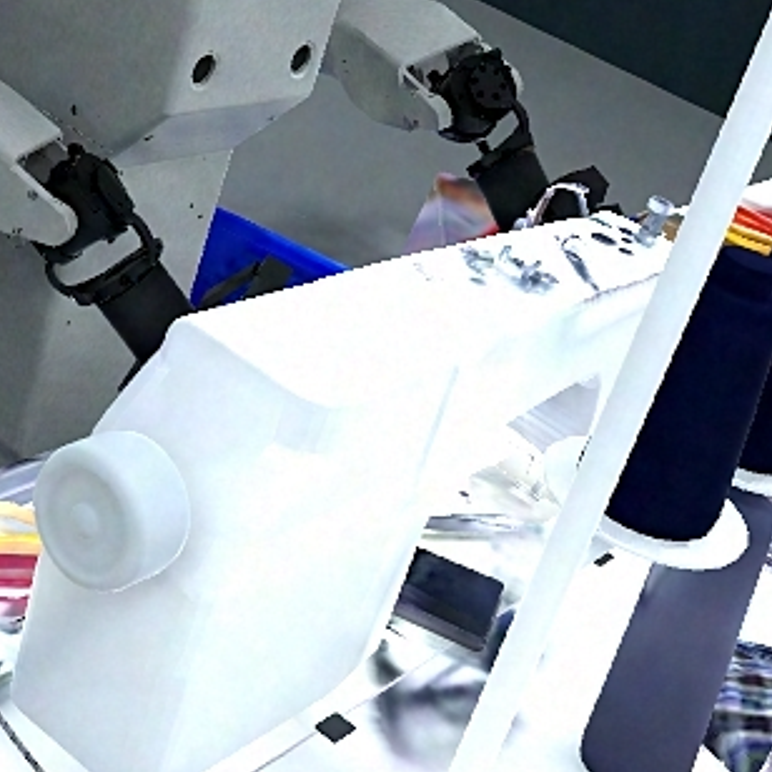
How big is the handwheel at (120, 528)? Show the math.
Actual size ≈ 7.9 cm
Opposite edges: (76, 441), (145, 578)
Size in the image = √((145 − 76)² + (578 − 441)²) = 153 px
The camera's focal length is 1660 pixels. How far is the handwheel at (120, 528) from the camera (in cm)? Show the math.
Distance from the camera = focal length × actual size / size in the image = 1660 × 7.9 / 153 = 85.7 cm
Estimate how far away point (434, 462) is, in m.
1.036
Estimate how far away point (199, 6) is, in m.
1.185
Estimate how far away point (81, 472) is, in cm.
85.3
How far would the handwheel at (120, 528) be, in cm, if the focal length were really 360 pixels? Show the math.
Distance from the camera = focal length × actual size / size in the image = 360 × 7.9 / 153 = 18.6 cm
